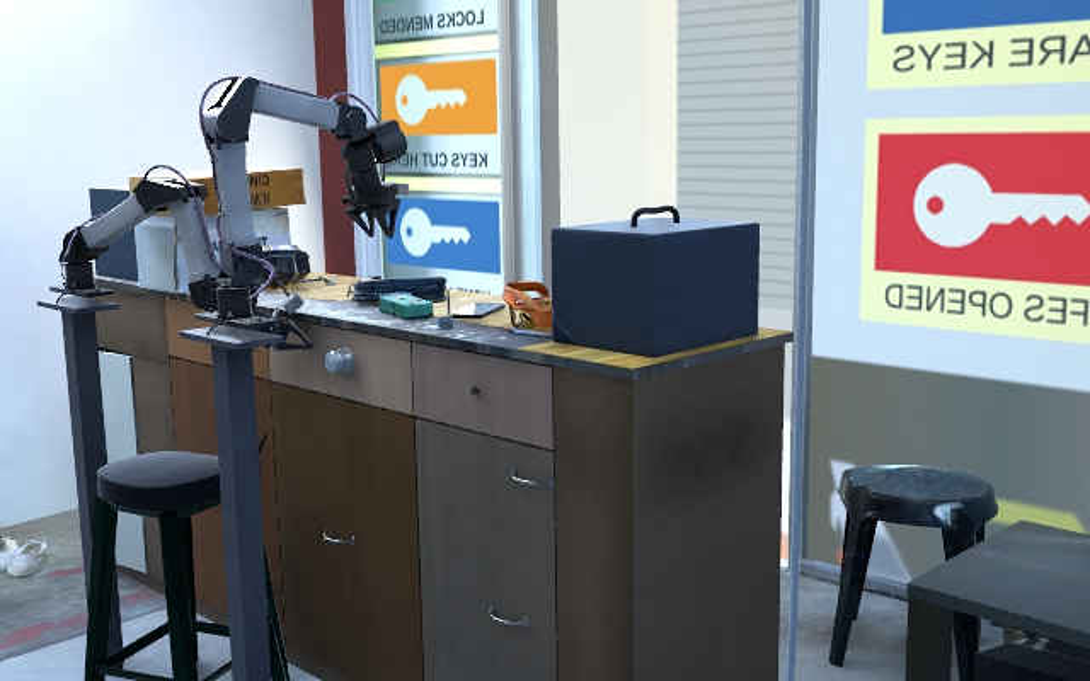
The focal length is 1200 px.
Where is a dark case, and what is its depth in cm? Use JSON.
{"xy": [712, 288], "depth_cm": 215.6}
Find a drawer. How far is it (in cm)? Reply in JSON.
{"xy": [510, 387], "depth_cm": 222.2}
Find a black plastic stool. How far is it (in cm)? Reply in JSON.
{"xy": [961, 528], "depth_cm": 272.5}
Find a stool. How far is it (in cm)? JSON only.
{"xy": [106, 526], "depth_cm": 263.6}
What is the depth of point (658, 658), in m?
2.141
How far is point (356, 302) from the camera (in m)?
2.822
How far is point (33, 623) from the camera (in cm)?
322.2
